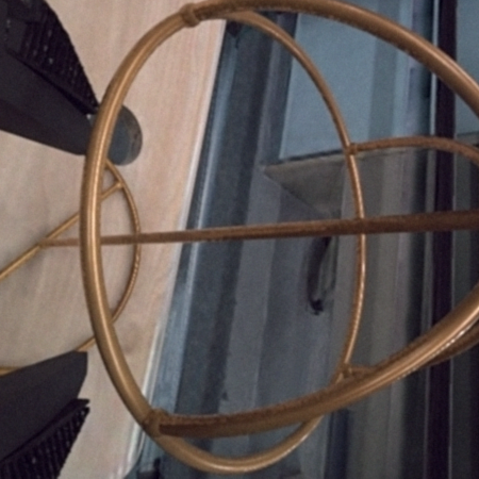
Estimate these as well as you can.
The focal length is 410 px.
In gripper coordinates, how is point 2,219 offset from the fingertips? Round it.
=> Left 8 centimeters, up 2 centimeters and forward 3 centimeters.
